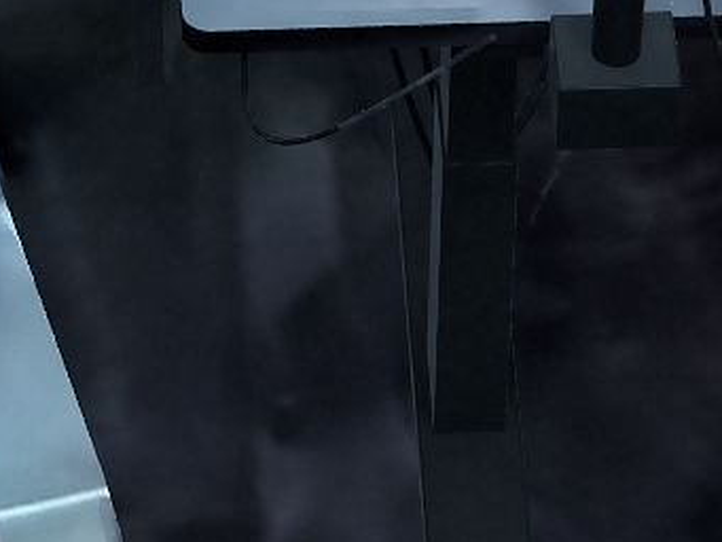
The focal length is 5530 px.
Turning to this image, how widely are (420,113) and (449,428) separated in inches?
11.84

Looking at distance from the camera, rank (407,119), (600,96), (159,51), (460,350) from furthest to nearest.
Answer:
(407,119) > (460,350) > (159,51) > (600,96)

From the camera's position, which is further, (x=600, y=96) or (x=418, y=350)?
(x=418, y=350)

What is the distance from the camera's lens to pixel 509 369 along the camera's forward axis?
3840 mm

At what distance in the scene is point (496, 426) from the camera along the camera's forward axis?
379.9 centimetres

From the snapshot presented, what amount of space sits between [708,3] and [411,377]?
0.776 meters

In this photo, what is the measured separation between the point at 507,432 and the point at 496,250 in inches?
7.43

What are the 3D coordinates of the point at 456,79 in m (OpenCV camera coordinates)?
(0.061, -0.123, 3.539)

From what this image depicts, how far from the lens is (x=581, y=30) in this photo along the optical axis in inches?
124.48

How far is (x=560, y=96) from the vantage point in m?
3.136

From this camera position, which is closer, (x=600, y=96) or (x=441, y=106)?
(x=600, y=96)

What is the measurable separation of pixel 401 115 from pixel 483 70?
46.7cm

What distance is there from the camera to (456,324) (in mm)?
3716

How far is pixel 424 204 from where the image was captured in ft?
12.931

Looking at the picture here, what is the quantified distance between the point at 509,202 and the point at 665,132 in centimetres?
47.0

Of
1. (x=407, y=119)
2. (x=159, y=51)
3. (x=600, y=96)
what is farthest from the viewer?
(x=407, y=119)

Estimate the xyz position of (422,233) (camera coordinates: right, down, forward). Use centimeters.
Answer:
(4.4, -2.6, 392.3)

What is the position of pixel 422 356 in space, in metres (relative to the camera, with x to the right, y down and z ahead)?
(0.043, 0.060, 3.847)

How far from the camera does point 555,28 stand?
10.376 ft

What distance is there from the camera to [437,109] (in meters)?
3.635

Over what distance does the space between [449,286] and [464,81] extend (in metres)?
0.197

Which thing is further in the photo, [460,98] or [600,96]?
[460,98]

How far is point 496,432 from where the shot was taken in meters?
3.802
